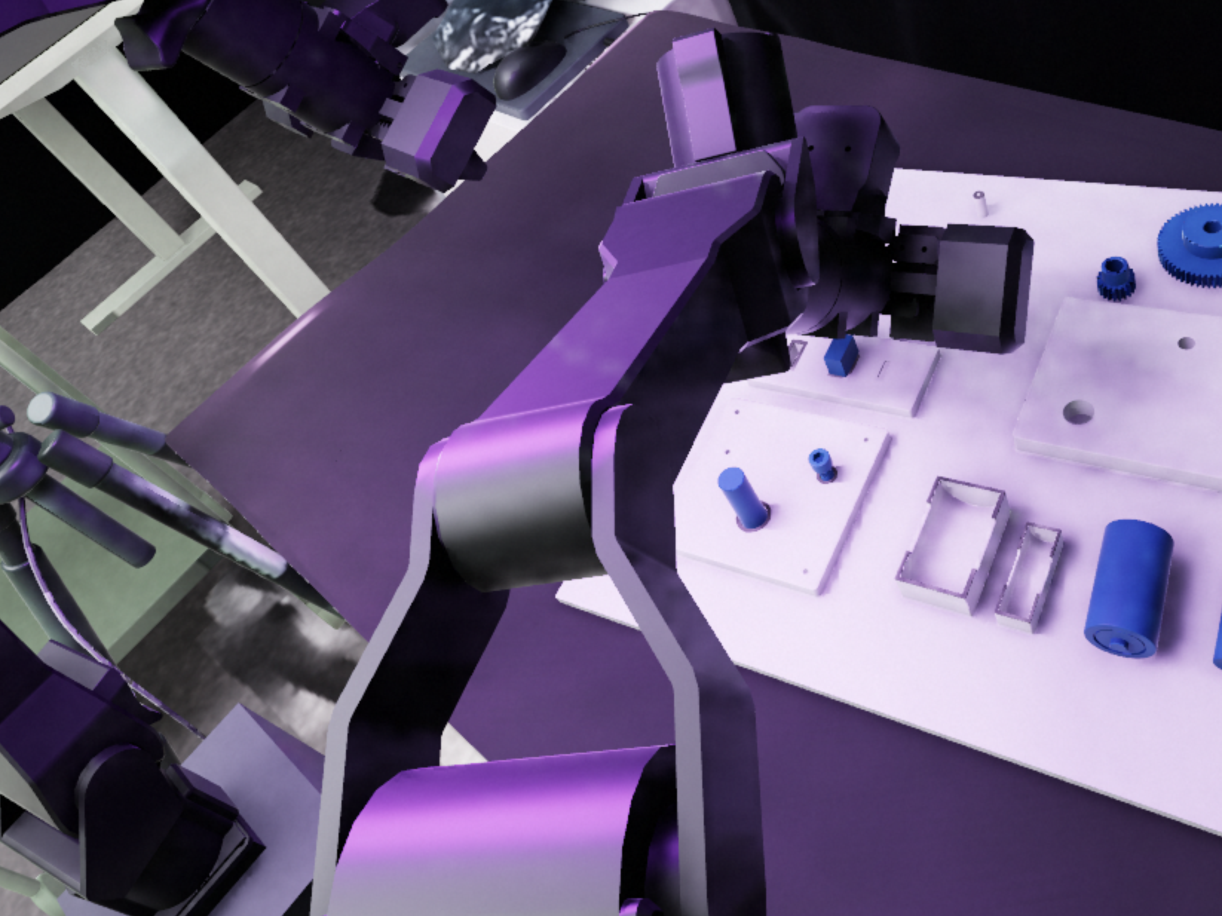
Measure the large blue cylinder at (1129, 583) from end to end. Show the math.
Physical span ≈ 6.5 cm
Opposite edges: (1117, 656), (1140, 521)
Span in the image = sqrt((1140 - 1117)^2 + (656 - 521)^2) = 137 px
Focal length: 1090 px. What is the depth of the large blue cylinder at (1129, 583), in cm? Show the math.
Depth = focal length * physical span / span in the image = 1090 * 6.5 / 137 = 51.7 cm
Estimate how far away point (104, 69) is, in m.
1.596
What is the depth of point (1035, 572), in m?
0.568
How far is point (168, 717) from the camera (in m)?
1.822
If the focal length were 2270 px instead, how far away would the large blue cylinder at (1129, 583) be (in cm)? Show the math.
Depth = focal length * physical span / span in the image = 2270 * 6.5 / 137 = 107.7 cm
